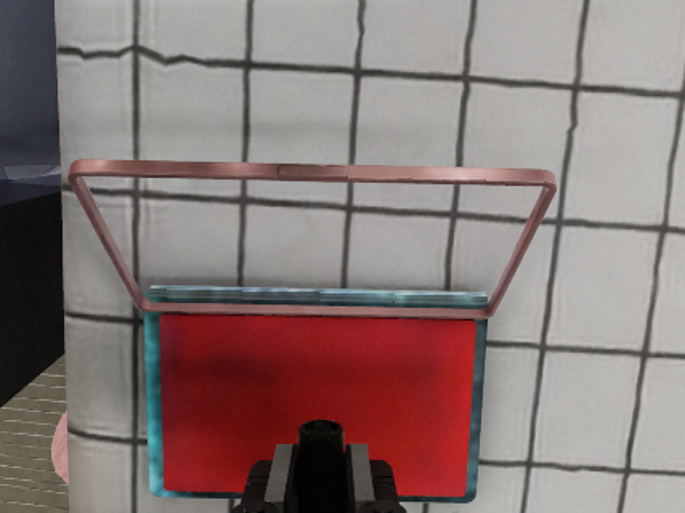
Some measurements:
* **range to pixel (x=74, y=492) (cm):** 27
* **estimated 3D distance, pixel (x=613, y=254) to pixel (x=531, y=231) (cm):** 8
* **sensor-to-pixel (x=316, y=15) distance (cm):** 24
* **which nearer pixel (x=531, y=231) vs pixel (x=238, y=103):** pixel (x=531, y=231)
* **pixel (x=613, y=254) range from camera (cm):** 25
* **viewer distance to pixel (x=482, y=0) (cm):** 24
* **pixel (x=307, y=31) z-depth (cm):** 24
